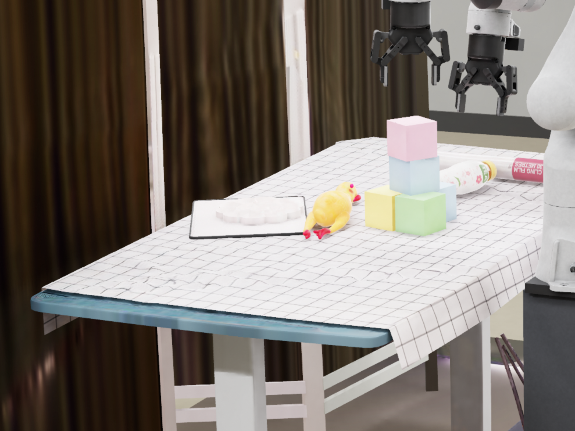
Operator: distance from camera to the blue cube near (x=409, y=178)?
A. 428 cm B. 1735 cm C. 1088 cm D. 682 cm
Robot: A.
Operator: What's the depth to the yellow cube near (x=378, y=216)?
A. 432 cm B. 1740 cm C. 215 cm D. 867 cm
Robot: A.
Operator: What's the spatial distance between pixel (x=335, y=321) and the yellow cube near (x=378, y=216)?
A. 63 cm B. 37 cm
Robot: A.
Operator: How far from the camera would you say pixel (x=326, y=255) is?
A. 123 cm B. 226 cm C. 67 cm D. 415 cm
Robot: D.
